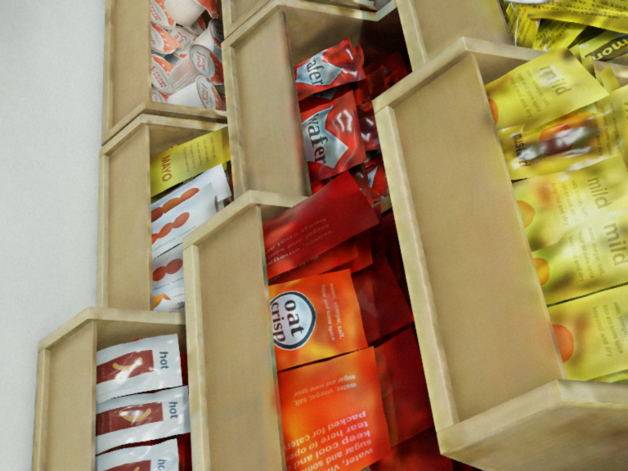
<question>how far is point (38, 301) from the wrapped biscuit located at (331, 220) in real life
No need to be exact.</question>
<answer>9 inches</answer>
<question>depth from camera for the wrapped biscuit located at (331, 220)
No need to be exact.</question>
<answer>18 inches</answer>
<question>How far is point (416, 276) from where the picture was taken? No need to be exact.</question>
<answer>15 inches</answer>
